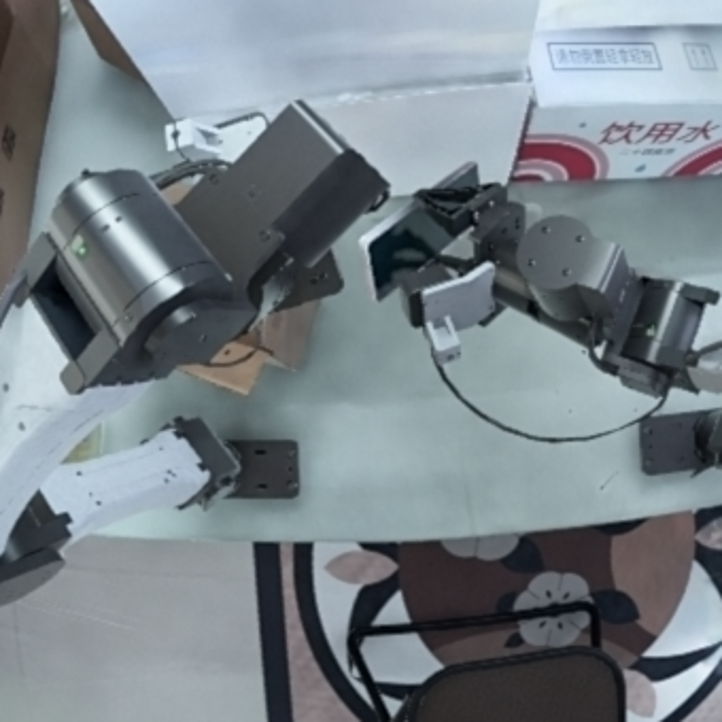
Q: At what distance from the camera does point column 667, row 408 appear, in millimetres? Number only.
A: 706
Q: Tell me the distance from the viewpoint to point column 701, row 298. (in millimetres) Number only.
A: 405
Q: Checking: how far is point column 258, row 175 from my camera right now, in millimetres? Number only.
A: 263
Q: Depth-wise, which is further back, point column 391, row 69 or point column 83, row 716?
A: point column 83, row 716
Q: Say which is nearer to the lens: point column 336, row 37 or point column 591, row 279.
A: point column 591, row 279
Q: what is distance between point column 83, row 716 and point column 701, row 298
(in millimetres) Number only.
A: 1479
